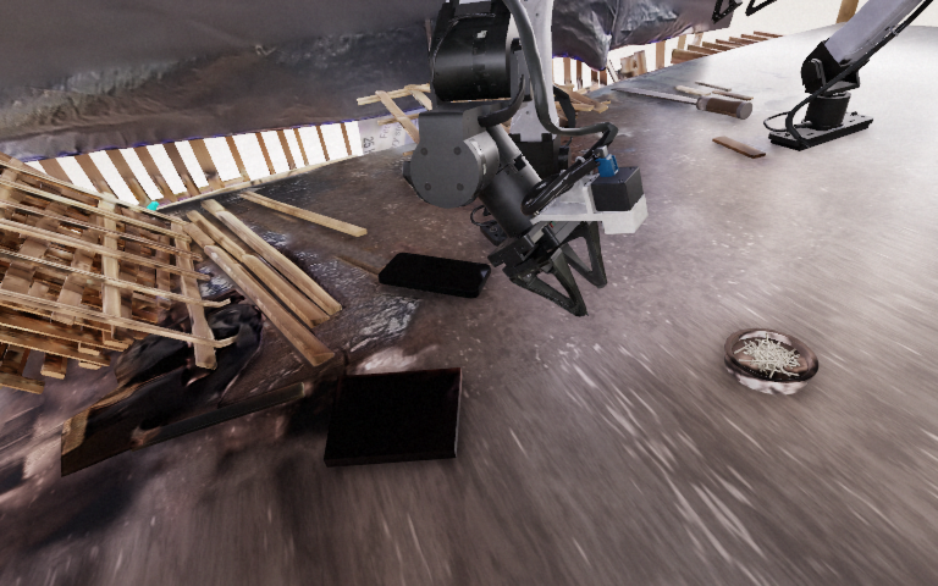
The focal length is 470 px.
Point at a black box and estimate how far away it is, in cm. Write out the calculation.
Position in the image: (384, 426)
Endpoints: (329, 421), (458, 412)
Apparent size = √((458 − 329)² + (421 − 412)²) = 129 px
Actual size ≈ 12.8 cm
Distance from the camera = focal length × actual size / apparent size = 470 × 12.8 / 129 = 46.6 cm
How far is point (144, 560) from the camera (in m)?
0.384
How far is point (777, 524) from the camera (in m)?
0.351
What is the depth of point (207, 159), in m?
1.709
